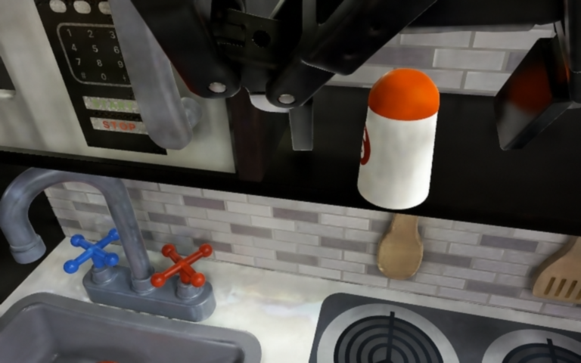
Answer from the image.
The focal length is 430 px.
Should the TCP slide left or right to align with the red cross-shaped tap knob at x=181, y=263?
left
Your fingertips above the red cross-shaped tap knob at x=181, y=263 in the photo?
yes
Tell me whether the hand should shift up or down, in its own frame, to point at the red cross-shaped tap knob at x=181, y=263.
down
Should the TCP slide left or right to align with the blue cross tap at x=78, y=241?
left
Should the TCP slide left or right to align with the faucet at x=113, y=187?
left
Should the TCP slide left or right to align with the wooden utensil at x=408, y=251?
right
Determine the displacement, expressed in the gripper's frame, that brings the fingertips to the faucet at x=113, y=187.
18.7 cm left, then 3.2 cm up, then 15.4 cm forward
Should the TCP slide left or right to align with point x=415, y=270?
right
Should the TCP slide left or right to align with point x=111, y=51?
left
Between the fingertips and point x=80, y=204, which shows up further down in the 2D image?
point x=80, y=204
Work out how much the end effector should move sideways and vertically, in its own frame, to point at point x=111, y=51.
12.6 cm left, then 4.9 cm up
